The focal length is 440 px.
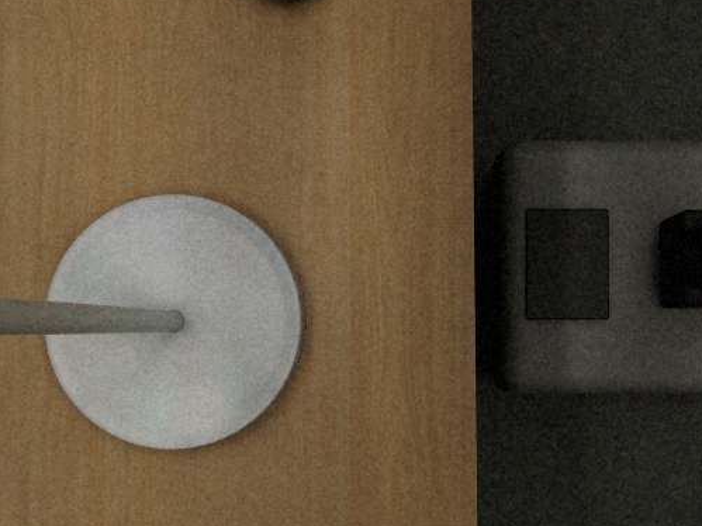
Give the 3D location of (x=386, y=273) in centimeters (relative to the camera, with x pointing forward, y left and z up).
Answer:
(37.6, -3.8, -1.2)

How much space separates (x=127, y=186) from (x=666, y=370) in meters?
0.811

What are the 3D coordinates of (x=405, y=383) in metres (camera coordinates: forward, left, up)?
(0.358, -0.052, -0.104)

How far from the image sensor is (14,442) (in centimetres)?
42.8

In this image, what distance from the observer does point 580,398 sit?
859 millimetres

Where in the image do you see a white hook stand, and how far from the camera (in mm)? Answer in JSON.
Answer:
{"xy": [137, 336], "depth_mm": 404}

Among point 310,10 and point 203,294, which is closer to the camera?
point 203,294

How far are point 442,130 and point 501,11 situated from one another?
0.835 m

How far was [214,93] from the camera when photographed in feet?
1.417

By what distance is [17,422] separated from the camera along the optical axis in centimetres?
43.0

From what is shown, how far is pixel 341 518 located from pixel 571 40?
108.4cm

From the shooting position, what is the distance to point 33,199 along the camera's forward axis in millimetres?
455

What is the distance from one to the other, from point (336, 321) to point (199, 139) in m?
0.193

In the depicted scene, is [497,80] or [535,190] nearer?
[535,190]

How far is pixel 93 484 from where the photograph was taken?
1.337ft

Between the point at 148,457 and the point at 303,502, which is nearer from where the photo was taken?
the point at 303,502

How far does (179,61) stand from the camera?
0.443m

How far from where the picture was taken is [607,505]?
811mm
